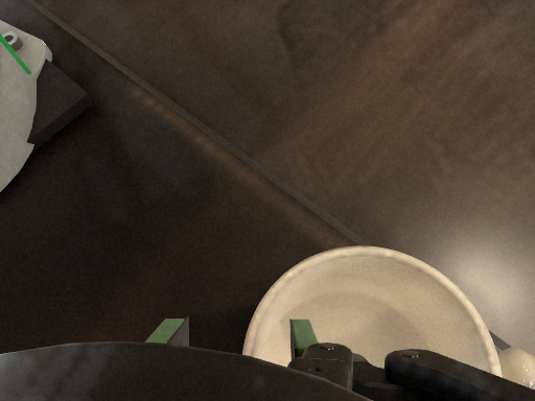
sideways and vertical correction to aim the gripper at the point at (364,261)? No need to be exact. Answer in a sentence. Centering the claw on the point at (364,261) means moving it 0.05m right and 0.03m up.
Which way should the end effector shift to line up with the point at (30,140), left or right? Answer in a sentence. To grasp the point at (30,140), the jaws have to slide left.
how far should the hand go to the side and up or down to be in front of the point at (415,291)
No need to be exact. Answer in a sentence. The sideways and vertical offset from the gripper's axis to the point at (415,291) is 0.07m right and 0.02m up.
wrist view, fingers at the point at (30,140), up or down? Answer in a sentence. For pointing at the point at (30,140), the required shift in the wrist image is up.
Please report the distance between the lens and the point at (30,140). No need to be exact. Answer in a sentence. Measured from the camera, the point at (30,140) is 0.29m away.
